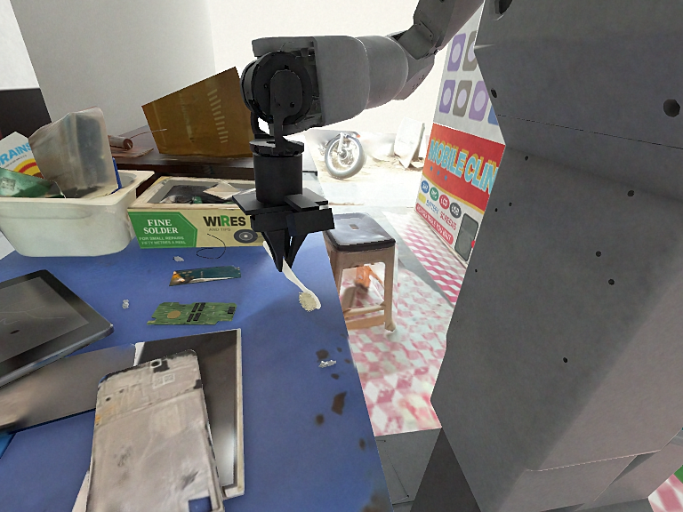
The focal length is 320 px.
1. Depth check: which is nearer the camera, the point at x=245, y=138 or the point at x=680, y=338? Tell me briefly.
That's the point at x=680, y=338.
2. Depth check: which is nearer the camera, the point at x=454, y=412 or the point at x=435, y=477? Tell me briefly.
That's the point at x=454, y=412.
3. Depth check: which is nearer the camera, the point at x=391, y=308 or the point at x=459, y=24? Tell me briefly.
That's the point at x=459, y=24.
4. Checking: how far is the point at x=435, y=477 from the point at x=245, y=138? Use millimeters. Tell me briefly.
It's about 772 mm.
